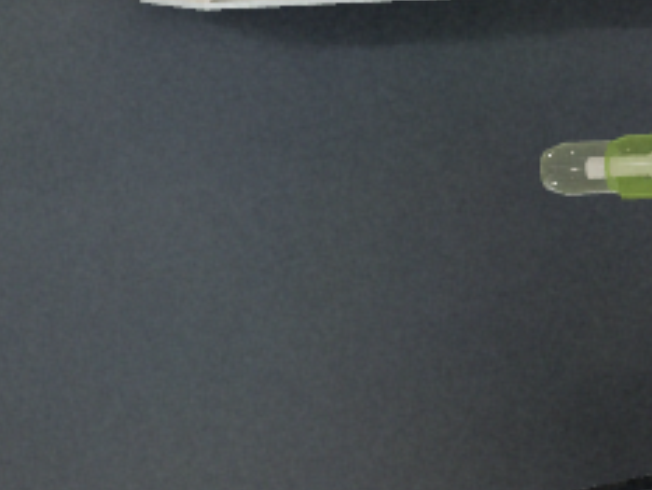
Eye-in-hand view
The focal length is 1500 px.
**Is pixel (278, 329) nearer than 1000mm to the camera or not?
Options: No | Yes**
Yes

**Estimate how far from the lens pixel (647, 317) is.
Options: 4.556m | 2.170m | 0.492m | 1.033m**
0.492m

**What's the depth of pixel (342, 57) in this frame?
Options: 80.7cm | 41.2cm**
41.2cm

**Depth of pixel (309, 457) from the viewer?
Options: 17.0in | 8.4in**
17.0in

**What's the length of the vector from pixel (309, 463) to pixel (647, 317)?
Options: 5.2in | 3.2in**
5.2in

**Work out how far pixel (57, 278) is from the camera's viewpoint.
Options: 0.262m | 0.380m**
0.380m

